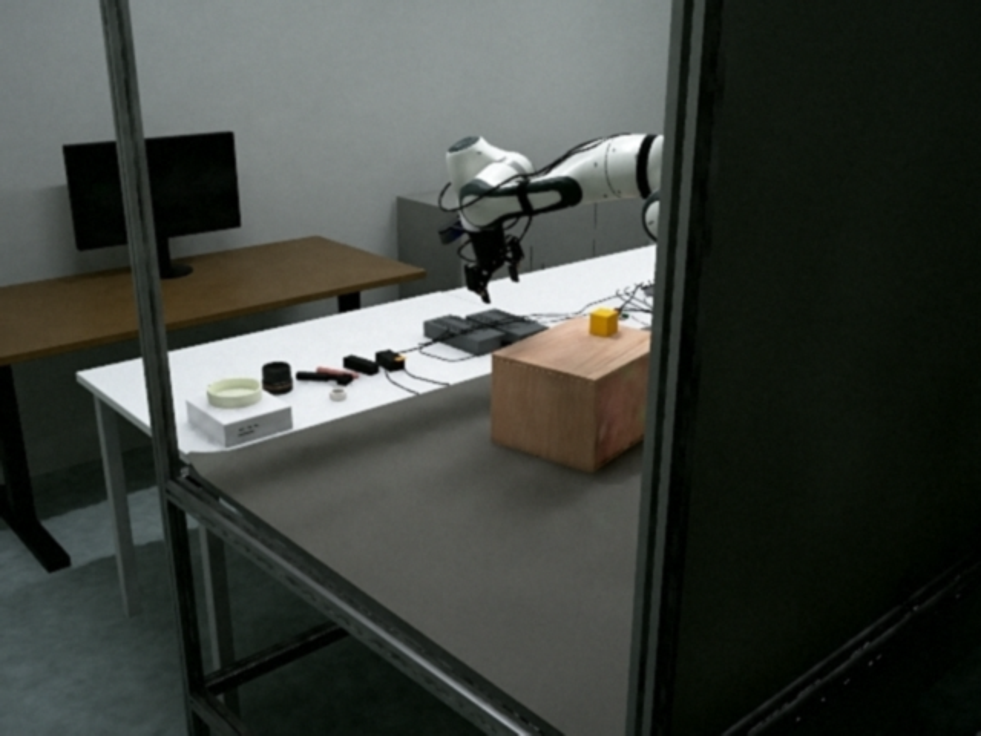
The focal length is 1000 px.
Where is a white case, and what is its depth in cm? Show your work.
Location: (229, 410)
Endpoints: (190, 423), (277, 398)
Size in the image = √((277 - 190)² + (423 - 398)²) = 91 px
True size ≈ 20.6 cm
Distance = focal length · true size / size in the image = 1000 · 20.6 / 91 = 226.4 cm
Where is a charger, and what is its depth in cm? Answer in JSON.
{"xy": [488, 339], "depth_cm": 276.3}
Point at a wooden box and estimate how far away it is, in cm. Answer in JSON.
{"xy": [575, 371], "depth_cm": 204.1}
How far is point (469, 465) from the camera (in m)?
2.104
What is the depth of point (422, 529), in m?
1.848
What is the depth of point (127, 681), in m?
2.597
